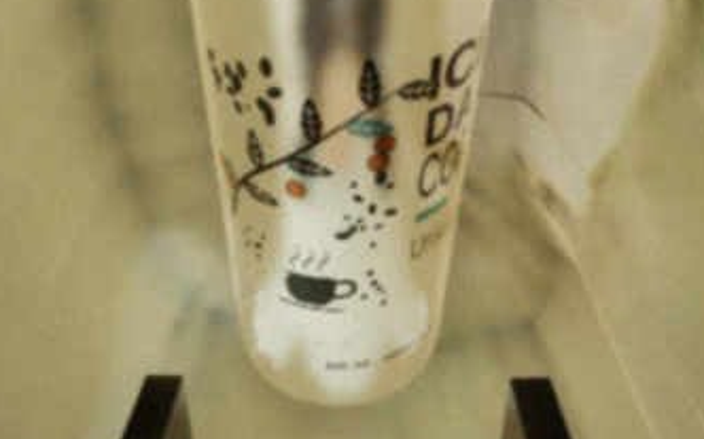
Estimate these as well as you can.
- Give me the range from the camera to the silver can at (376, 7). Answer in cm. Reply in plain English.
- It's about 10.4 cm away.
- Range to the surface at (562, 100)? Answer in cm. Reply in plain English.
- I'd estimate 14.2 cm.
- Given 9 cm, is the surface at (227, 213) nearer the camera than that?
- no
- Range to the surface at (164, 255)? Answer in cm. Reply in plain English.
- It's roughly 20.0 cm from the lens.
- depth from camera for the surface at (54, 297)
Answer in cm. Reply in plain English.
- 14.9 cm, roughly.
